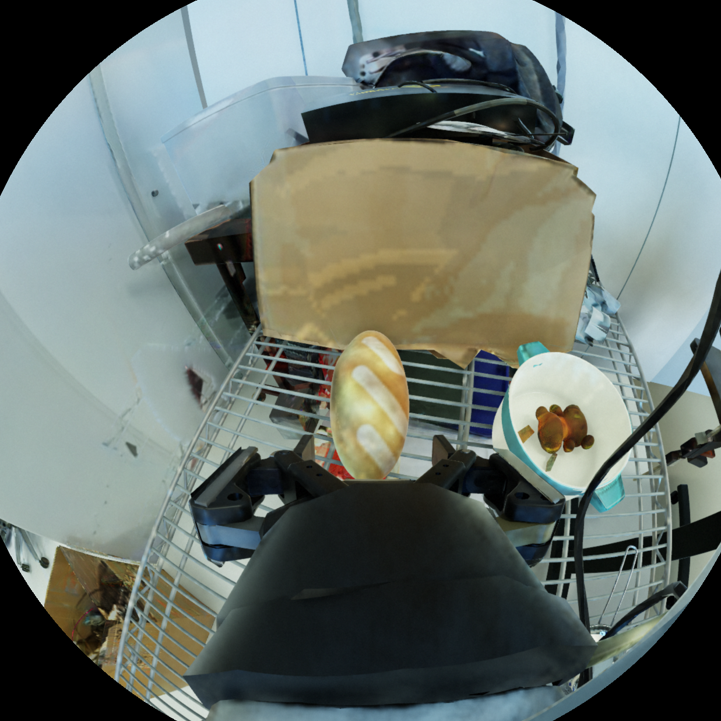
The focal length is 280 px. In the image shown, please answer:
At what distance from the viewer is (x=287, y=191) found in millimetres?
249

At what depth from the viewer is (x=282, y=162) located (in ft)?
0.774

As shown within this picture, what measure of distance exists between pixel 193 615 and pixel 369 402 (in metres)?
0.971

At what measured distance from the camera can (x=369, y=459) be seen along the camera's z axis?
17.9 cm

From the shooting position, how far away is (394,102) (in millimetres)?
192

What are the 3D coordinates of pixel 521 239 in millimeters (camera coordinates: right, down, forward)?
(154, -116, 217)

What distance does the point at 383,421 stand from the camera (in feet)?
0.612

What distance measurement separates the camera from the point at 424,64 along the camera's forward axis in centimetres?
29.1

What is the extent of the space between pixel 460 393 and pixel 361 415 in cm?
55.6

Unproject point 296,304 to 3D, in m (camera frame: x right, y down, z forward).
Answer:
(-0.072, -0.064, 0.305)

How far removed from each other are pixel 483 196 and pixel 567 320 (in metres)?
0.160

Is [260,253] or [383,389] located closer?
[383,389]

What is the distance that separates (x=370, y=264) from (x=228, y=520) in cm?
24.8

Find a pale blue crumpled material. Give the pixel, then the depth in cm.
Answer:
[604, 302], 30.3 cm

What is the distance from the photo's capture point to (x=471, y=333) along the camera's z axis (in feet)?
0.888

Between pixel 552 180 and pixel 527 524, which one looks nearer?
pixel 527 524

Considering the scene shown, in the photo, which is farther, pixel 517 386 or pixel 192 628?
pixel 192 628

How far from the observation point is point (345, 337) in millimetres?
296

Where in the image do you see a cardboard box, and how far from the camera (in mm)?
(319,225), 260 mm

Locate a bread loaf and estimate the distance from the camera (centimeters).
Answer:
[365, 417], 18.8 centimeters
